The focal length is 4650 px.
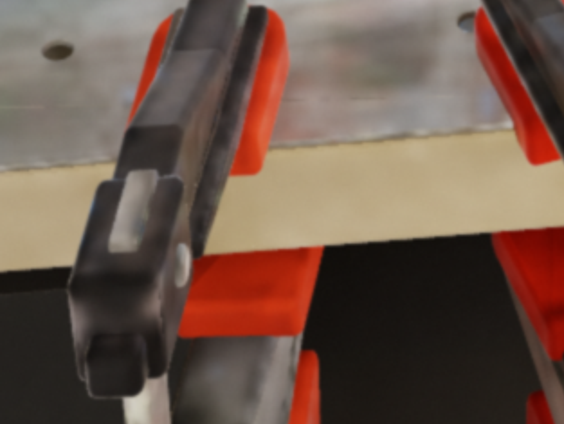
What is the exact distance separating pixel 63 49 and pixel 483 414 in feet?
0.470

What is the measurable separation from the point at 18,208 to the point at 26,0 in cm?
5.1

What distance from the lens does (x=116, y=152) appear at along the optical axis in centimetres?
86.5

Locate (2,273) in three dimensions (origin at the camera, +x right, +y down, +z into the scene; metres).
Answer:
(-0.058, 0.013, 0.965)

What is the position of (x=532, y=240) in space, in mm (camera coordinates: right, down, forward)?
(49, 6, 903)

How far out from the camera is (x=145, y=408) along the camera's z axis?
2.671 ft

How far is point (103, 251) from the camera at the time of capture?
793 mm

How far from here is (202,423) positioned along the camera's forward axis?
876 mm

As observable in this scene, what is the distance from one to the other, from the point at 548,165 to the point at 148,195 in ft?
0.328

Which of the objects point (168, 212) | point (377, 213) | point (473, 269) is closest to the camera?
point (168, 212)

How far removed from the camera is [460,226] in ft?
2.874

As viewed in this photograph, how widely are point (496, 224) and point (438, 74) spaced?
30mm

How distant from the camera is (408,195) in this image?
87.1cm

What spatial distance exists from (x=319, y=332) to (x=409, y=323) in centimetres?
1.9

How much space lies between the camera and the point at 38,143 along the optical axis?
869mm

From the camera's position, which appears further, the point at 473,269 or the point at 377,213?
the point at 473,269

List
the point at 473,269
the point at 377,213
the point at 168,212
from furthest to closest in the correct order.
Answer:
the point at 473,269 → the point at 377,213 → the point at 168,212

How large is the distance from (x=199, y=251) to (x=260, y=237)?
0.060m

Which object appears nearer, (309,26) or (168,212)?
(168,212)

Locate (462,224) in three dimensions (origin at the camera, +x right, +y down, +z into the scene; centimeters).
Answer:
(3.4, 0.2, 87.6)

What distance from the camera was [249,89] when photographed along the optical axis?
853mm

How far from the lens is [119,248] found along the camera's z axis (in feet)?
2.597
